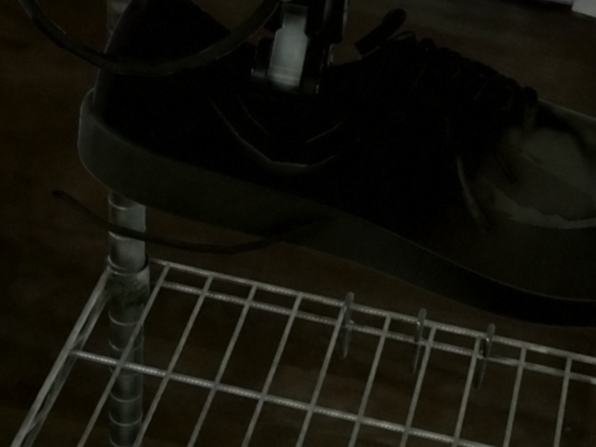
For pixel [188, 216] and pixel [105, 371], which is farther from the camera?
pixel [105, 371]
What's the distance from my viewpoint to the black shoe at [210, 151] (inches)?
26.1 inches
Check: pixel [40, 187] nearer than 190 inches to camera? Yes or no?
yes
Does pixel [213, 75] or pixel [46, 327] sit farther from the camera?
pixel [46, 327]
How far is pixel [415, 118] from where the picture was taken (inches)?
25.1 inches
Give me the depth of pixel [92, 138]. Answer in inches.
27.0 inches
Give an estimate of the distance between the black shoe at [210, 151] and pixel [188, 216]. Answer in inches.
1.6 inches
